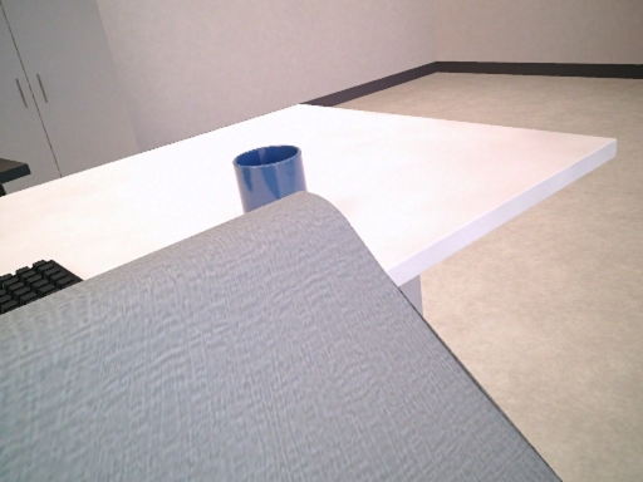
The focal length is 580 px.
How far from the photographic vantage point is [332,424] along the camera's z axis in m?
0.304

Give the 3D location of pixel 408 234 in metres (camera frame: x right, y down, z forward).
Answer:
(0.097, -0.008, 0.641)

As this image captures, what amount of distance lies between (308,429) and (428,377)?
8.1 cm

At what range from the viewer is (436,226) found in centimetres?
64.8

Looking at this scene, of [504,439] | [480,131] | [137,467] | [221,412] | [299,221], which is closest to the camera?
[137,467]

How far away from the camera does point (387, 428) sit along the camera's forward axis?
31.2 cm

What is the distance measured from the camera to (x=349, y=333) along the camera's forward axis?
33.8 cm

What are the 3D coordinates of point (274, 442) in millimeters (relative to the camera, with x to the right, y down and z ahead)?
(-24, 101, 291)

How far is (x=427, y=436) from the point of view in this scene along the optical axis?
1.036 feet

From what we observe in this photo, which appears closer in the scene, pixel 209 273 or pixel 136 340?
pixel 136 340

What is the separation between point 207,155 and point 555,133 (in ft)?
1.969

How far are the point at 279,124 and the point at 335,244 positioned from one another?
2.897 feet

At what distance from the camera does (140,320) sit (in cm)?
30.0

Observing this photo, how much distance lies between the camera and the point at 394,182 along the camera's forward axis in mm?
796

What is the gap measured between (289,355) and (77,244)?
0.536 meters

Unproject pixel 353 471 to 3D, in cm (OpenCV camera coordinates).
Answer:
(1.6, 11.7, 29.4)

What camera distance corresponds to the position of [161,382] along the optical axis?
0.288 metres

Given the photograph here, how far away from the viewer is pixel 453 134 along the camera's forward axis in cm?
96.2

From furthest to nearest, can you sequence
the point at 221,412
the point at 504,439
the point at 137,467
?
1. the point at 504,439
2. the point at 221,412
3. the point at 137,467

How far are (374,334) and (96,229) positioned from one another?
575 mm

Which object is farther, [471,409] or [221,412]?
[471,409]

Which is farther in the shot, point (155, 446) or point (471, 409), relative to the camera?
point (471, 409)

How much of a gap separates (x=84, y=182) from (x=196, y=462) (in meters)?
0.854
